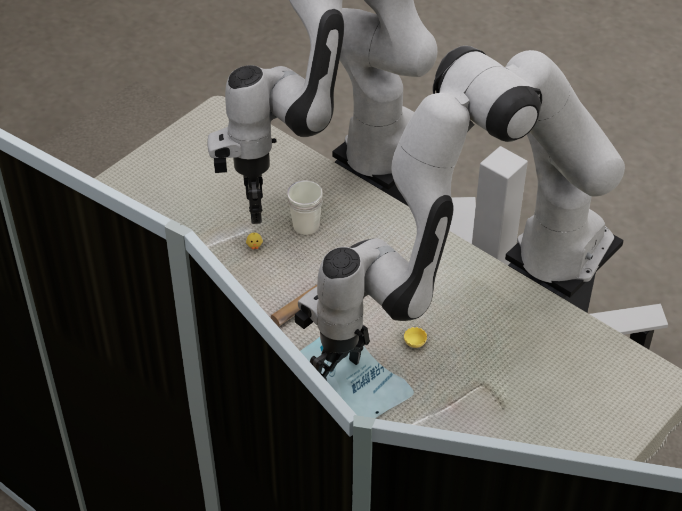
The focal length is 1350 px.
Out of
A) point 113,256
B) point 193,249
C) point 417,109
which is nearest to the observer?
point 193,249

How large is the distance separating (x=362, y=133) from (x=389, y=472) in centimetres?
133.0

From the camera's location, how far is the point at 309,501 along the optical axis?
6.756 ft

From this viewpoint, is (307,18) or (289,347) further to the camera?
(307,18)

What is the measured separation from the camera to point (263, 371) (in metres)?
1.972

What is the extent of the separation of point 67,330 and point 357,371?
59.6 centimetres

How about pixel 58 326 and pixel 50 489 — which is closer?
pixel 58 326

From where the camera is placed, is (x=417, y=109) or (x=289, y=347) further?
(x=417, y=109)

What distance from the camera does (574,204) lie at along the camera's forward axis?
8.938 ft

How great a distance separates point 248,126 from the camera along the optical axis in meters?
2.694

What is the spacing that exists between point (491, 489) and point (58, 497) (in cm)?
154.8

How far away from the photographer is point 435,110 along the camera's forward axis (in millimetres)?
2352

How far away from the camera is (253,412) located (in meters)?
2.100

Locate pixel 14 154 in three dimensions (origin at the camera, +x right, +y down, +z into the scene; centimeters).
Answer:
(-52.0, -16.1, 214.7)

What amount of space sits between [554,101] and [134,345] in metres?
0.876

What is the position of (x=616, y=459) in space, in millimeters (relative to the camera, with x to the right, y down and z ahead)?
(352, 261, 1721)

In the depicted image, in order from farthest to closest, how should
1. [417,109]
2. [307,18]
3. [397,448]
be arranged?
[307,18], [417,109], [397,448]

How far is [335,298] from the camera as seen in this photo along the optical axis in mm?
2468

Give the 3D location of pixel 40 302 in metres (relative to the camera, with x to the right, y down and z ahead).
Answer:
(-0.544, 0.085, 2.441)

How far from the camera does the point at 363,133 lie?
3.029 m

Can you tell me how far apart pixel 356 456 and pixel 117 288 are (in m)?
0.614

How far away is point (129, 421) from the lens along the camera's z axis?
2.535 meters

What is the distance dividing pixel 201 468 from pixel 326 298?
385mm
